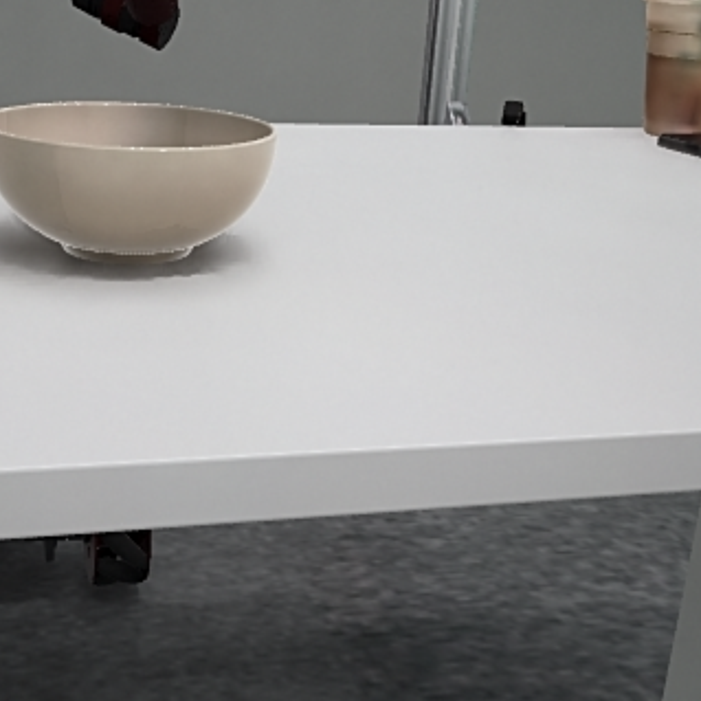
Operator: At what distance from the camera does the beige bowl at pixel 121,190 appear, in centimeters? Number only.
Robot: 56.4
Operator: Give me the range from the camera to the iced coffee cup at pixel 675,91. (in centimeters) Number only.
Robot: 114.7
Operator: How far does the camera sit from the point at 376,475, in centimeters? Number only.
Robot: 42.2
Operator: Compute the depth of the point at 609,225 in camera coordinates. (in centimeters) Number only.
Robot: 78.8
Operator: How far apart, point to point, are the iced coffee cup at pixel 675,91 and the point at 609,225, in centimeters? Number only.
Robot: 41.2
Operator: Tell me how far into the scene the point at 187,363 sits, measured from the camera. (in centimeters) Number only.
Robot: 48.3
